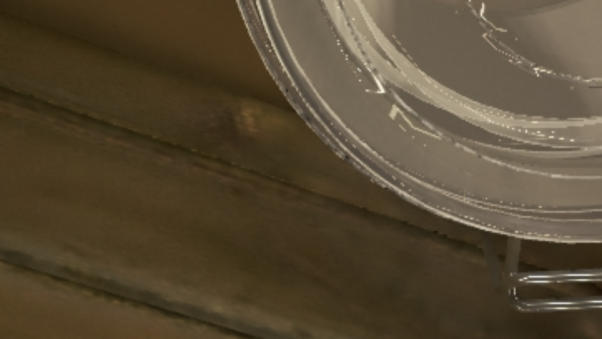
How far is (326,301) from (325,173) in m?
0.045

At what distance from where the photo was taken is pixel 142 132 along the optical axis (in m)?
0.240

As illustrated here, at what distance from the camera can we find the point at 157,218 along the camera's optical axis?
21.7 cm

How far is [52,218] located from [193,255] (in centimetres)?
2.4

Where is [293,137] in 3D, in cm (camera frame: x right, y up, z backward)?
(-0.2, 0.7, -26.2)

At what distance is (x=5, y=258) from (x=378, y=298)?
0.065m

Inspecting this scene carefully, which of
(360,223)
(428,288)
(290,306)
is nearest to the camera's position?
(290,306)

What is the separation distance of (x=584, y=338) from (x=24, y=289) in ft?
0.354

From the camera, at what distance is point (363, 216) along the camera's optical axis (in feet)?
0.818

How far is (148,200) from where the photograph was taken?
221 mm

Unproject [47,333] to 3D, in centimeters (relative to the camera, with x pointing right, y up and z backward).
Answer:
(-3.6, -2.3, -17.8)

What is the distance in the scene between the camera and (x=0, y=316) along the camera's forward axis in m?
0.178

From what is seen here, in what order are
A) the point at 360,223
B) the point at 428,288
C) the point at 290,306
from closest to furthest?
the point at 290,306, the point at 428,288, the point at 360,223

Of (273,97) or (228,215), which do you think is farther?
(273,97)

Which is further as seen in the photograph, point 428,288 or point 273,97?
point 273,97

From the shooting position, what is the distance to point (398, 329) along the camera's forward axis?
0.213 metres

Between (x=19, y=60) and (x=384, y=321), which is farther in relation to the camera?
(x=19, y=60)

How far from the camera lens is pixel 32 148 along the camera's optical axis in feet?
0.730

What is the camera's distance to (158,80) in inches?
10.33

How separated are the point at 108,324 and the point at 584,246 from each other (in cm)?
12.3

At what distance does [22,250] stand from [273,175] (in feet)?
0.206

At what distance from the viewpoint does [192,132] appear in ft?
0.812

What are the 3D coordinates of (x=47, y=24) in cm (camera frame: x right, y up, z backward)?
(-5.3, 3.0, -26.5)
